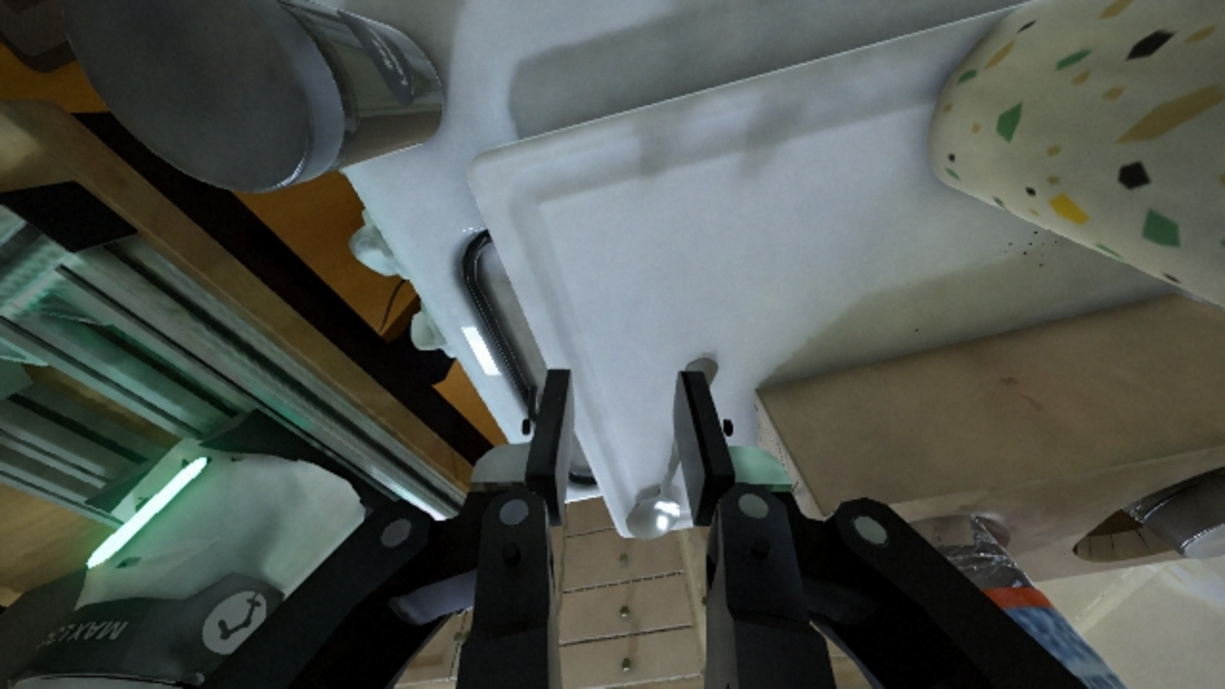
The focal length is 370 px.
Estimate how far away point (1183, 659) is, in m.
0.499
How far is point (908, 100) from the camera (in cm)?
13.5
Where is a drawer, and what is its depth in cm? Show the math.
Position in the image: (661, 598)
Endpoints: (560, 618), (688, 599)
Span in the image = sqrt((688 - 560)^2 + (618 - 599)^2) = 129 px
Physical span ≈ 46.6 cm
Distance = focal length * physical span / span in the image = 370 * 46.6 / 129 = 133.7 cm
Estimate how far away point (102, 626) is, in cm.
21.5
